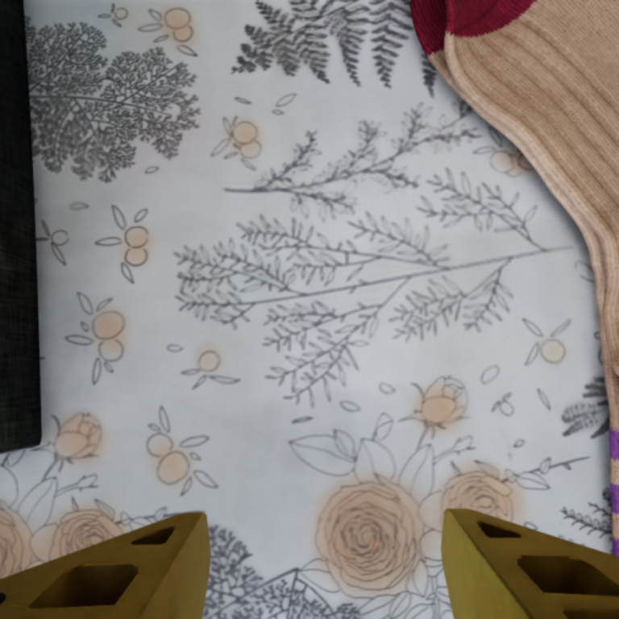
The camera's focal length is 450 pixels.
How far is the point at <359, 103> located from the point at <85, 141>? In centimeters, please. Just the number. 11.5
How far is the point at <285, 417> located from the point at <334, 525>? In centimeters, please. Just the number. 4.4
How far is the point at <582, 397> located from the point at <71, 583>? In centimeters, please. Just the number. 17.3
Distance of the point at <334, 525> from the lens? In centimeters, please. Just the number. 16.7
how far away is the point at <85, 141> from the camera in this shot
In centimeters, please. Just the number. 18.7
Tell me the distance from the viewpoint to the point at <285, 417>. In centimeters, please. Just the number. 17.2
Say the depth of the point at <195, 601>. In centimeters, please. Just the number. 8.1
